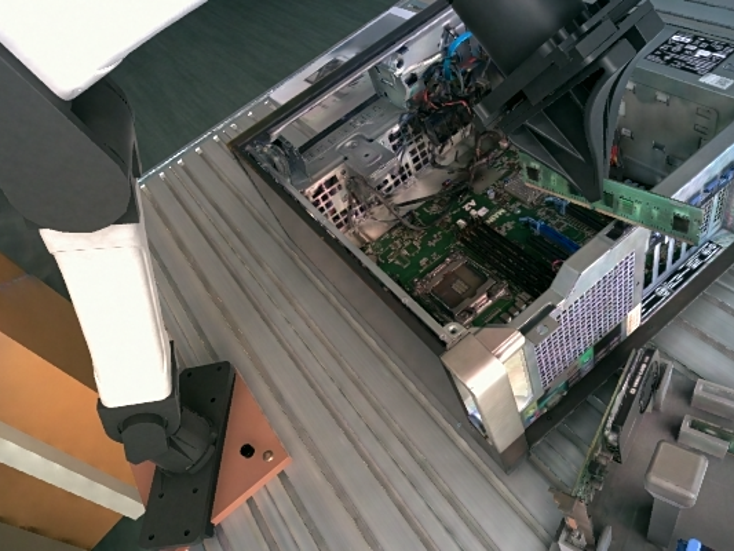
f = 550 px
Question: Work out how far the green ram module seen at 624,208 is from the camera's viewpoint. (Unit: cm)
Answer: approx. 35.6 cm

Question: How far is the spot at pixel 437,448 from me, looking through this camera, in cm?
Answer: approx. 53.6 cm

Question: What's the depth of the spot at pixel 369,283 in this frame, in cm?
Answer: approx. 46.2 cm

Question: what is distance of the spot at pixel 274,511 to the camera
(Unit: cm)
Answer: approx. 55.4 cm

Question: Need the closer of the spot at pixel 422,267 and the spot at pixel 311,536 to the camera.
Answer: the spot at pixel 311,536

